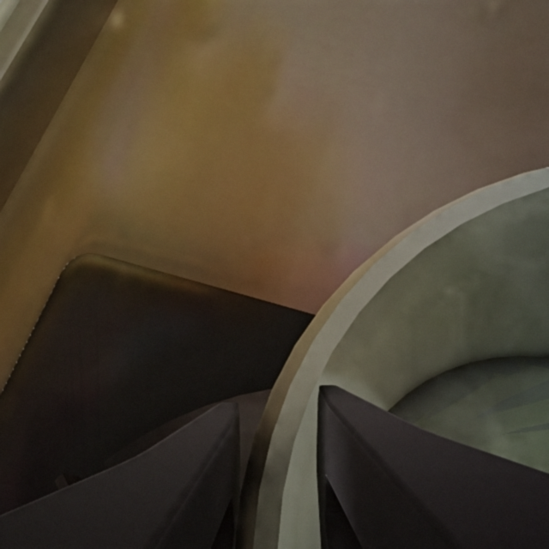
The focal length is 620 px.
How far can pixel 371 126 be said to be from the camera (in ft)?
1.012

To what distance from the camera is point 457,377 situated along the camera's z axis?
0.175 meters

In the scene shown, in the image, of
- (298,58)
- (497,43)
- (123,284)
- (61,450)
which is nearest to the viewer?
(61,450)

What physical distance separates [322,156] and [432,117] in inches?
2.24

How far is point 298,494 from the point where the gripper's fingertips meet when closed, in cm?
3.9

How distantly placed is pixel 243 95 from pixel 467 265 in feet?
0.784

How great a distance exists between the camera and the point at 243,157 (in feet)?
1.039

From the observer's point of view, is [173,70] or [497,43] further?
[173,70]

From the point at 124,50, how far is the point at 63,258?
0.442 feet

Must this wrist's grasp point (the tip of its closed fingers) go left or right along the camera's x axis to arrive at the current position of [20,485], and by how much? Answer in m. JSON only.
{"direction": "left", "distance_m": 0.109}

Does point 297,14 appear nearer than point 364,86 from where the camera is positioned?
No

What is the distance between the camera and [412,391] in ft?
0.576

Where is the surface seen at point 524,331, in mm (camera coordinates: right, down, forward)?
(65, 15, 159)

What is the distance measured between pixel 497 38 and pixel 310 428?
0.267 m

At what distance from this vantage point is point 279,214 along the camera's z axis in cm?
29.9

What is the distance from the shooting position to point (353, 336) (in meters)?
0.114

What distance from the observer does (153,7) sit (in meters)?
0.372

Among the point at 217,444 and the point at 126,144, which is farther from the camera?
the point at 126,144

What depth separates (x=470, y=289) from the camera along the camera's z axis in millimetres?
133

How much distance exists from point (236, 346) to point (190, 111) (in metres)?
0.140

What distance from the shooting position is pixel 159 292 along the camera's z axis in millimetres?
286

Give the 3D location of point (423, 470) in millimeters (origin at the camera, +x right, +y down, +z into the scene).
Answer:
(10, 14, 43)

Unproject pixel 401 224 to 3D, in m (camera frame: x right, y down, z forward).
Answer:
(0.059, -0.023, 0.284)

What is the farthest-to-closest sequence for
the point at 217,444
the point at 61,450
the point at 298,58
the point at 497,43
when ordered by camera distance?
the point at 298,58 → the point at 497,43 → the point at 61,450 → the point at 217,444

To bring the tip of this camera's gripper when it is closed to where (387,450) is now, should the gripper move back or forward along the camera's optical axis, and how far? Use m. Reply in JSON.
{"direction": "back", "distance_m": 0.044}

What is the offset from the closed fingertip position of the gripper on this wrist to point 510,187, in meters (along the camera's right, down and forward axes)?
(0.032, -0.036, -0.008)
